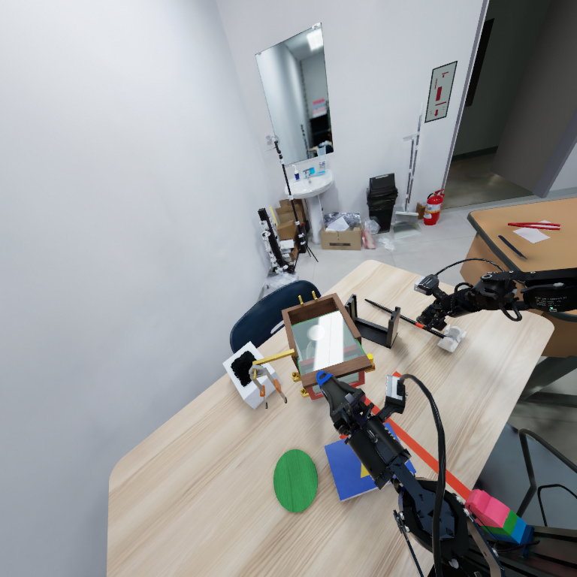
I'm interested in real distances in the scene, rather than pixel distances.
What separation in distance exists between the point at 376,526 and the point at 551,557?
0.777 feet

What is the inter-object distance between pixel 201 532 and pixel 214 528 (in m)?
0.030

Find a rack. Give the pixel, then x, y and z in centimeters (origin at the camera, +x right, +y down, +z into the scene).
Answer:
[366,327], at (27.0, 13.7, 68.4)

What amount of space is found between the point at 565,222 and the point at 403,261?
114.5 centimetres

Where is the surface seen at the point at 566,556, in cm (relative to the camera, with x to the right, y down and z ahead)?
(32.8, 31.6, 23.2)

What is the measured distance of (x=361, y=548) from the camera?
362mm

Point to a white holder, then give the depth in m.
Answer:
(450,344), 0.538 m

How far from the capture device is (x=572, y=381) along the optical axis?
0.985 metres

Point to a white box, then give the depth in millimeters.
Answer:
(251, 396), 550 millimeters

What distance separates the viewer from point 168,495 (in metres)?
0.492

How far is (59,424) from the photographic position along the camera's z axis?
2.080 ft

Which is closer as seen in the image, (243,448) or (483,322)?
(243,448)

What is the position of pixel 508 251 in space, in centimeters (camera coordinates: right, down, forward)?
(83.8, -14.2, 75.1)

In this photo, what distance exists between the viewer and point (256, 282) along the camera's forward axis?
198.5 centimetres

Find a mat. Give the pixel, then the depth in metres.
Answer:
[303, 476], 0.449 metres

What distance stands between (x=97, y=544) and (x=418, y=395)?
3.996ft

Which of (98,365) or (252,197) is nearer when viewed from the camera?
(98,365)

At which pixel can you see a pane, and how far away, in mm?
(319, 348), 408 mm

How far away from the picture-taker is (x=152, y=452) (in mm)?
574

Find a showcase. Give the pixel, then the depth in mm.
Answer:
[310, 310], 522 mm

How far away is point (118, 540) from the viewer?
1.493ft

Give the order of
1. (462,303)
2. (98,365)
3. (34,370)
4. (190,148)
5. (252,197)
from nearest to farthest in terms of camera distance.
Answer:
(462,303), (34,370), (98,365), (190,148), (252,197)

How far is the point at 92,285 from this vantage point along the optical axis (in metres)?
0.735
